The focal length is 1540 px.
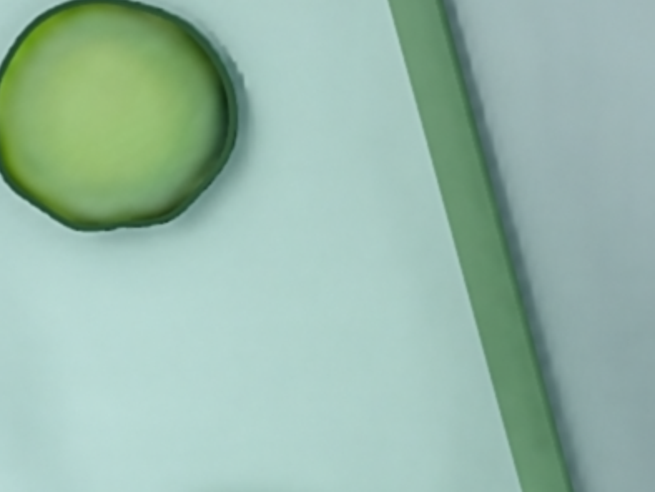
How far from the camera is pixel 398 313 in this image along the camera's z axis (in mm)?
208

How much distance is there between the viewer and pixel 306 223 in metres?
0.206

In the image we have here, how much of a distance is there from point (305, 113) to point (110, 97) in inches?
1.01

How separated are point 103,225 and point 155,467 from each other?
3.5cm

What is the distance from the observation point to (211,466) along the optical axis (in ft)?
0.689

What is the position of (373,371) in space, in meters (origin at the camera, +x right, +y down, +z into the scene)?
(0.006, 0.017, 0.209)

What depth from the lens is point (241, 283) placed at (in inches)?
8.12

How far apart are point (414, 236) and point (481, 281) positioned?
11 mm

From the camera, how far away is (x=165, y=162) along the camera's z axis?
198mm

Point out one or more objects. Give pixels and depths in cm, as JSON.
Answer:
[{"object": "green cucumber slice", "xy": [98, 138], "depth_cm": 19.7}]

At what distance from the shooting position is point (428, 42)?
0.667ft

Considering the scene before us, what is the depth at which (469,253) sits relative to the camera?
208mm

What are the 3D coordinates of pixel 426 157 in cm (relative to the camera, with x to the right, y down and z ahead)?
(1.3, -1.2, 20.5)

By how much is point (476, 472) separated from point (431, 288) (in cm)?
2.7

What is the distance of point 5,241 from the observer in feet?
0.667
